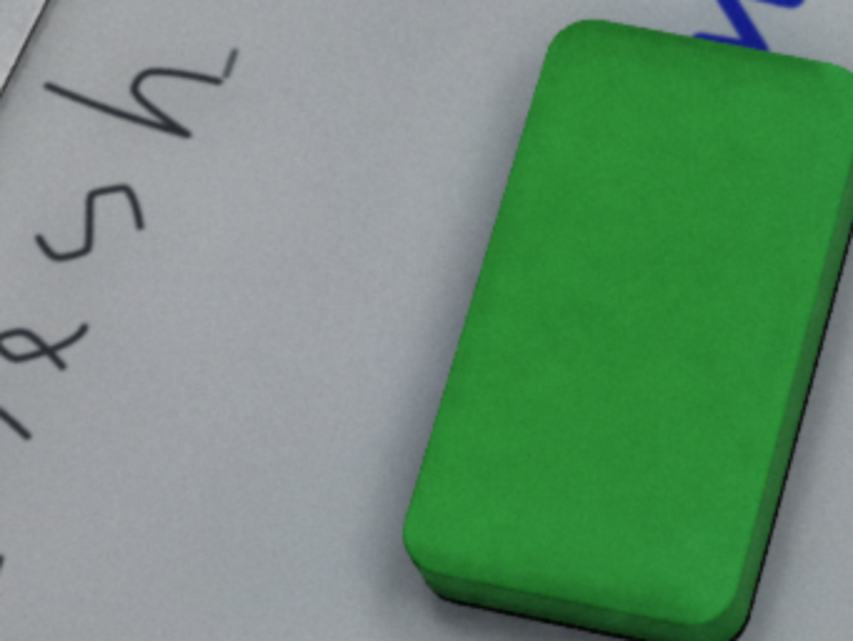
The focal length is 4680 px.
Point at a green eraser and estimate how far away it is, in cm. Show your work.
Pixel: (586, 429)
Opposite edges: (475, 288), (812, 378)
Size in pixels = sqrt((812 - 475)^2 + (378 - 288)^2) = 349 px
Physical size ≈ 5.8 cm
Distance from the camera = focal length * physical size / size in pixels = 4680 * 5.8 / 349 = 77.8 cm
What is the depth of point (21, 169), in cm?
82.1
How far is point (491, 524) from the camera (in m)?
0.766
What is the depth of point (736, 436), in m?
0.771
